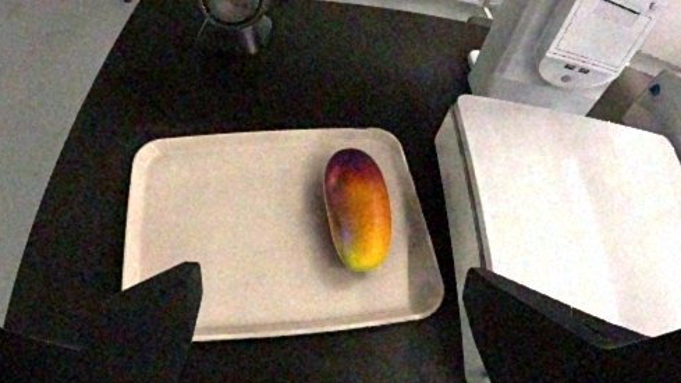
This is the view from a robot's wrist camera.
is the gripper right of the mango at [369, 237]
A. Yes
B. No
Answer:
B.
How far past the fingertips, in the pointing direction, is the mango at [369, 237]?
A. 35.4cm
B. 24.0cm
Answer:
B.
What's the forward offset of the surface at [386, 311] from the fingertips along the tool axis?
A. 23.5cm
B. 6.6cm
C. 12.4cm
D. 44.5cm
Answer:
A.
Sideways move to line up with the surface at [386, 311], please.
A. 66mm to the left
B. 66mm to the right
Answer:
B.
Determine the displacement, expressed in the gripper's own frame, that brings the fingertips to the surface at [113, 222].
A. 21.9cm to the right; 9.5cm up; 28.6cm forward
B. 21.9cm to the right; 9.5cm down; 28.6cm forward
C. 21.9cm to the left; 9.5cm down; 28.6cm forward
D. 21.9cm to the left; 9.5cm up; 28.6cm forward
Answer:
C.
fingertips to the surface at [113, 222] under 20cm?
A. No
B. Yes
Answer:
A.
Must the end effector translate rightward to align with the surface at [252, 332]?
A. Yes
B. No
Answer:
B.
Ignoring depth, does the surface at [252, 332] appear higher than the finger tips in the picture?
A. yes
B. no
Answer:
B.
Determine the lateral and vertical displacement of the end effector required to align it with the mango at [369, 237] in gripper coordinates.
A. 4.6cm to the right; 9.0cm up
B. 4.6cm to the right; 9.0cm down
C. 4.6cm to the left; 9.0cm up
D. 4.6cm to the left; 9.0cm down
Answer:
B.
